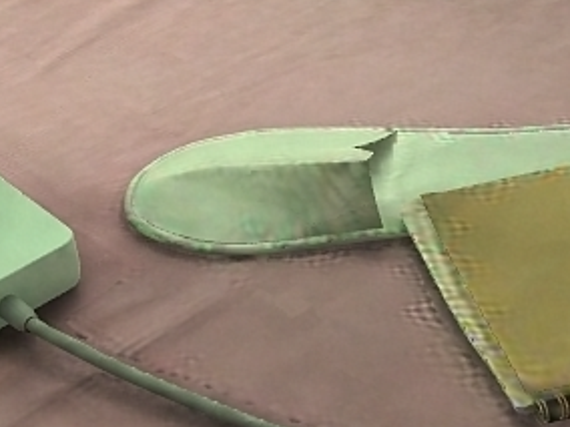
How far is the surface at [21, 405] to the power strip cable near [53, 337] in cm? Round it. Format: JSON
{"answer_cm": 3}

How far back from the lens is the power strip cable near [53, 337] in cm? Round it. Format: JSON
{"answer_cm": 47}

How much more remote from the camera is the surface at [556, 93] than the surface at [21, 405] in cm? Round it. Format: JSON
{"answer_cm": 18}

